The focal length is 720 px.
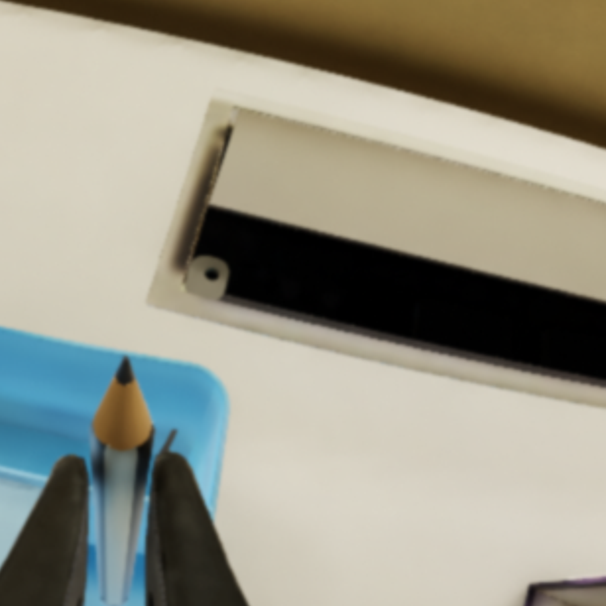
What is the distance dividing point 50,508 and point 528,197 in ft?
1.24

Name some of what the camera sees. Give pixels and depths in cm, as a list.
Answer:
- pencil (130, 418): 7.8 cm
- grey cable tray cover (461, 211): 37.5 cm

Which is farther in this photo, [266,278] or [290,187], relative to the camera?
[266,278]

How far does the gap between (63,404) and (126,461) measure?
18.7cm

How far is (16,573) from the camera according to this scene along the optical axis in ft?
0.22

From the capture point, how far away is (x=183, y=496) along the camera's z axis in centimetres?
8.7

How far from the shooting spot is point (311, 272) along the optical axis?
500 millimetres

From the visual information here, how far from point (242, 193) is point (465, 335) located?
218mm

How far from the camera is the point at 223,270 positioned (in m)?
0.36

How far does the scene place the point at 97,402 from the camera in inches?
9.98

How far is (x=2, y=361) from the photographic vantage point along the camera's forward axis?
0.23 metres

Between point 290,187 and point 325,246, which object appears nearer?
point 290,187

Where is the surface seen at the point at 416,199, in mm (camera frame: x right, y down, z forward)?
(59, -52, 372)

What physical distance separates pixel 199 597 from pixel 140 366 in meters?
0.16

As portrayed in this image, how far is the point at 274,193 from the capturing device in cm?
34.0

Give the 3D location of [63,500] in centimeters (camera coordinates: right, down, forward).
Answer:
(-2.8, 2.5, 8.4)

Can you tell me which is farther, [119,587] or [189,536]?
[119,587]

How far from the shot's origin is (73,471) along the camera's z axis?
90 millimetres
